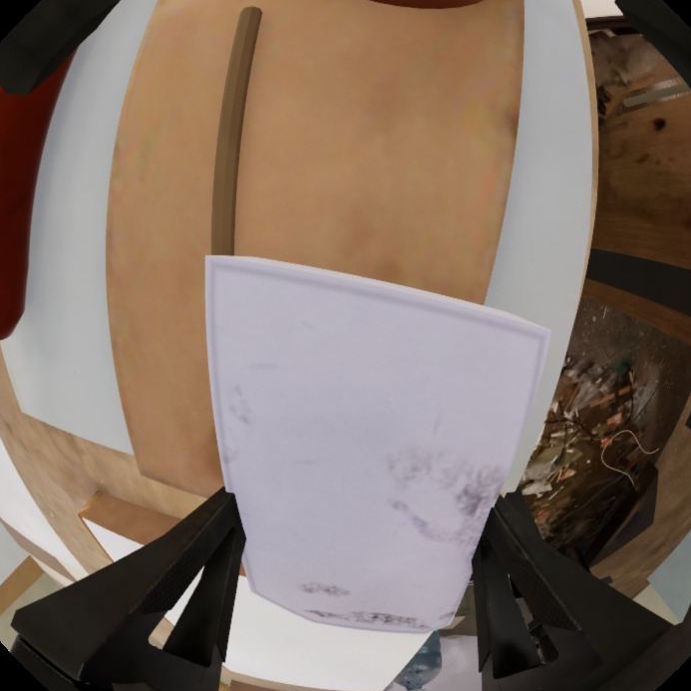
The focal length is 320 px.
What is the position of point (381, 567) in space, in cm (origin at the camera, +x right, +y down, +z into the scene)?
(1.1, 7.2, 8.6)

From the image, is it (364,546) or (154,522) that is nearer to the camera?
(364,546)

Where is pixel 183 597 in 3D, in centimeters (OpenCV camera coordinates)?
(-15.1, 23.4, 20.3)

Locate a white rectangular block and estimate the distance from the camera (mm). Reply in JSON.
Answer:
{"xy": [345, 498], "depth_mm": 79}

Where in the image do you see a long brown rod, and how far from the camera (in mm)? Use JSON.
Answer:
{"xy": [239, 68], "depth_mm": 82}

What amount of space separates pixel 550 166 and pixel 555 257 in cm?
4.2

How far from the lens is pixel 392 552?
8.3 cm

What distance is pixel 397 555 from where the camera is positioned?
0.274ft

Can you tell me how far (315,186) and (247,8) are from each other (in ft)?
0.290

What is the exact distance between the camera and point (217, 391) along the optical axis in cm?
7.6

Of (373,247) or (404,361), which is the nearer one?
(404,361)

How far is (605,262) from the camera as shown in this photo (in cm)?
29.5

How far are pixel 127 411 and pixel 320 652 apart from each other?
317mm

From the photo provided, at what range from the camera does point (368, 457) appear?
2.96 inches

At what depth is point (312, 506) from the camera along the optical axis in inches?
3.21

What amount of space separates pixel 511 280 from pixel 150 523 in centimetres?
29.5

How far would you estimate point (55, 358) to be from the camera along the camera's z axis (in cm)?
16.0

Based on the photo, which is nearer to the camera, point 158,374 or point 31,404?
point 158,374

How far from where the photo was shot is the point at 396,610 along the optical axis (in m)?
0.092
